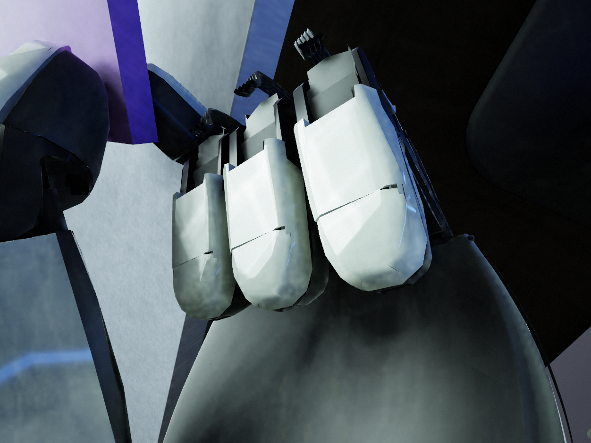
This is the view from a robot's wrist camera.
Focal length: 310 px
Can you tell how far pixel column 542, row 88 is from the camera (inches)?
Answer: 18.6
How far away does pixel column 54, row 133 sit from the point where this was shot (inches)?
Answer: 2.5
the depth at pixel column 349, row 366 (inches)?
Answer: 2.5
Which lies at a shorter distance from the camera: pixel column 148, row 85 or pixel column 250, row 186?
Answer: pixel column 250, row 186
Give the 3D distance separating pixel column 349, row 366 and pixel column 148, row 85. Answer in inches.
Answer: 3.5
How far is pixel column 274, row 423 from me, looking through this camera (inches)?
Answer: 2.5
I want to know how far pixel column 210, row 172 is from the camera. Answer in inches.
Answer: 3.3
